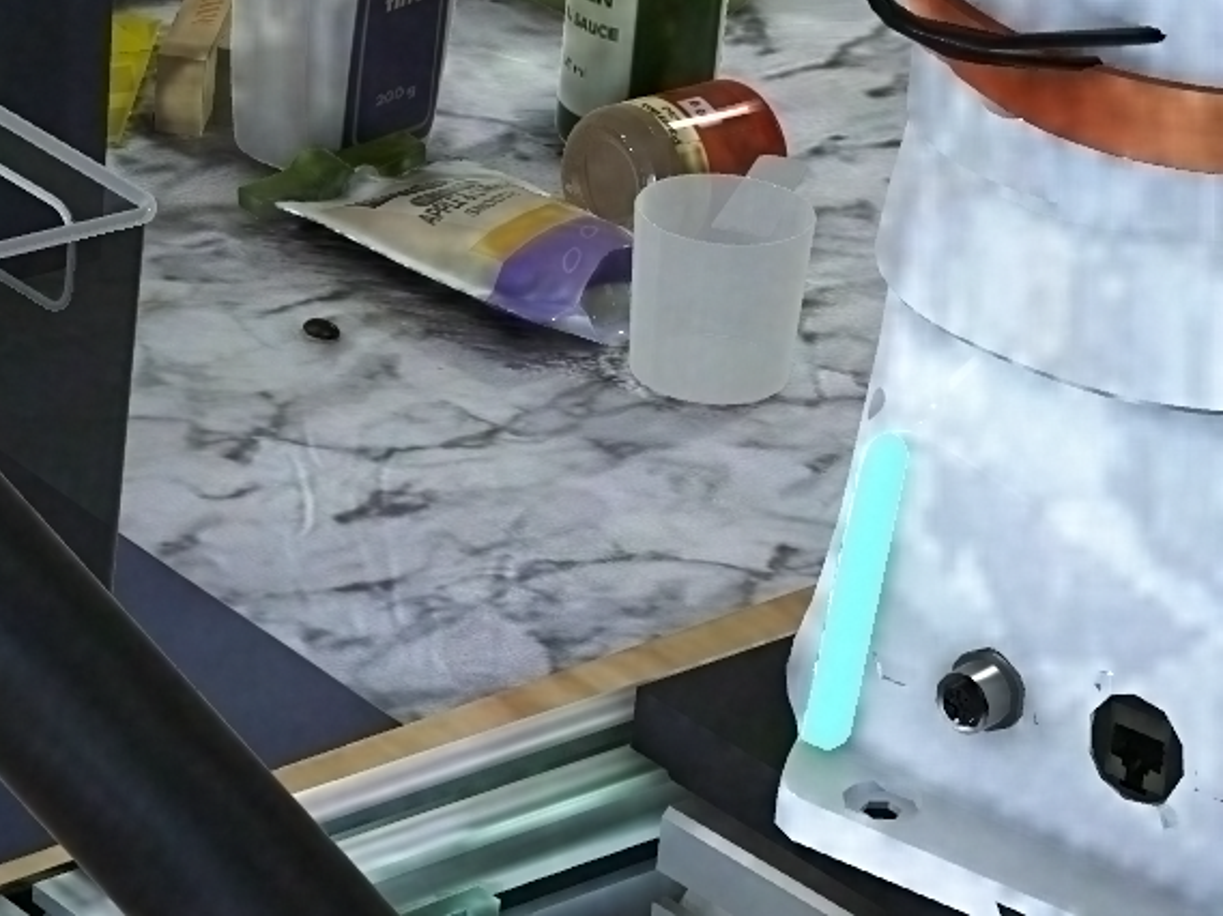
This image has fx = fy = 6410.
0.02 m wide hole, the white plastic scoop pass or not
nope
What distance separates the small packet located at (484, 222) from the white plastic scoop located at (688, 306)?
0.08 m
